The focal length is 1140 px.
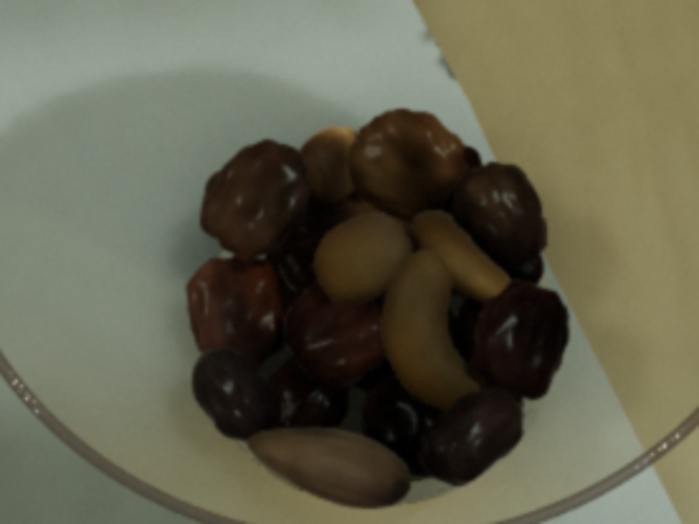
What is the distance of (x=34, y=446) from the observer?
17.1 centimetres

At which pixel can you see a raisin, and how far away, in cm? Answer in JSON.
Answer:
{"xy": [520, 221], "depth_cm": 16.5}

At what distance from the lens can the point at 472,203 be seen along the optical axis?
16.5 centimetres

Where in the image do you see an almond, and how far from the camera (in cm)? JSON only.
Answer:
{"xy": [355, 482], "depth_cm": 15.1}

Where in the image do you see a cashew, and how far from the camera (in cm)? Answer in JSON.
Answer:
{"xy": [429, 380], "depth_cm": 15.8}

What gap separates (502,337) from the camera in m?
0.15

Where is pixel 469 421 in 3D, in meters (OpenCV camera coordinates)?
(0.016, 0.021, 0.150)

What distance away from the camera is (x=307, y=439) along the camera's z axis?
155mm

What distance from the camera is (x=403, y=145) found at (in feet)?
0.55

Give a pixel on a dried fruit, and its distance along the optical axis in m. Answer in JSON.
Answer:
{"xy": [525, 355], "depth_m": 0.156}

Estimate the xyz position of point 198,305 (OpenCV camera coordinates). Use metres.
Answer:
(-0.022, 0.006, 0.170)

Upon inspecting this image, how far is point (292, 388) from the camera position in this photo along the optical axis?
0.537 feet

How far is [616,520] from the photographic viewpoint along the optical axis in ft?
0.54

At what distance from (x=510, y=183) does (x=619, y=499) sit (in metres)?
0.05

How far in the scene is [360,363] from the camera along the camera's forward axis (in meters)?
0.16
